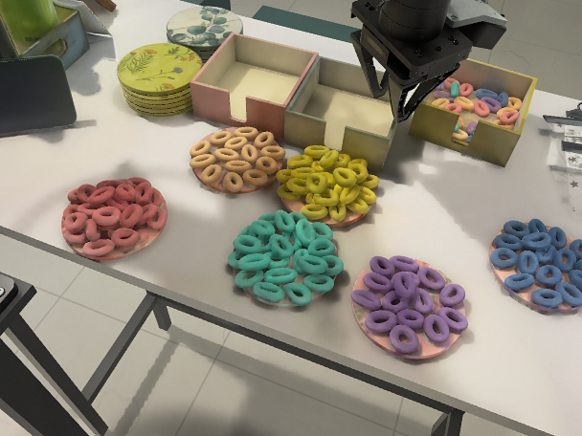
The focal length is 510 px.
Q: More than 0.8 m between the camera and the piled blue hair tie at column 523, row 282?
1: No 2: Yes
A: 1: No
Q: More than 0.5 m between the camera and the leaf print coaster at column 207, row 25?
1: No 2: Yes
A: 2: Yes
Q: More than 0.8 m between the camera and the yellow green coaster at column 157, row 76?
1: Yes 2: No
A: 2: No
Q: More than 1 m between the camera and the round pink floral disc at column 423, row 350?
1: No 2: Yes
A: 1: No
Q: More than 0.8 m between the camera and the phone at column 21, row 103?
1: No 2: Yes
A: 1: No
